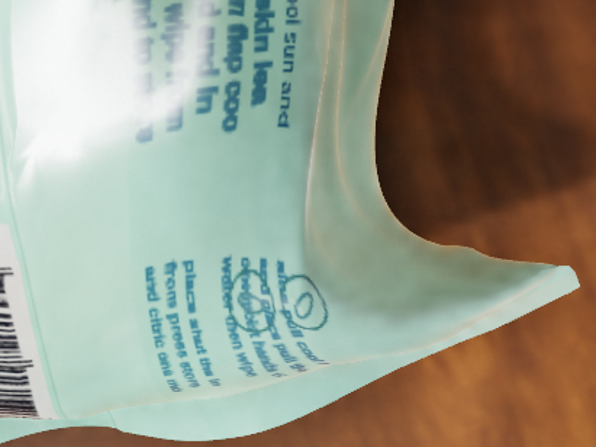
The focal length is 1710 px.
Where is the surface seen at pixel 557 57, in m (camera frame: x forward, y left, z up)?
(0.199, -0.030, 0.019)

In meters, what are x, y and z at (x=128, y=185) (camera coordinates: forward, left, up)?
(0.154, 0.015, 0.003)

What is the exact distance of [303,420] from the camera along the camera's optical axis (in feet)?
0.72

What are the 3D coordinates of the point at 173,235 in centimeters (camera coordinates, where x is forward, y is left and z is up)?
(15.6, 1.1, -0.1)

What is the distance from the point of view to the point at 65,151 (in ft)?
0.50

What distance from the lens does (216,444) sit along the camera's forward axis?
21.9cm

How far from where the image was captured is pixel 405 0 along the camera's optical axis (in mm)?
195

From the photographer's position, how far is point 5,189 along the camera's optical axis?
15.7 centimetres

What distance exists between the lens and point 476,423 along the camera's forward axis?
220 millimetres

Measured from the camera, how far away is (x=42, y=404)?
0.17 metres

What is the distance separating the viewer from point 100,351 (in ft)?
0.55

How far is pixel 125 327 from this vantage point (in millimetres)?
165
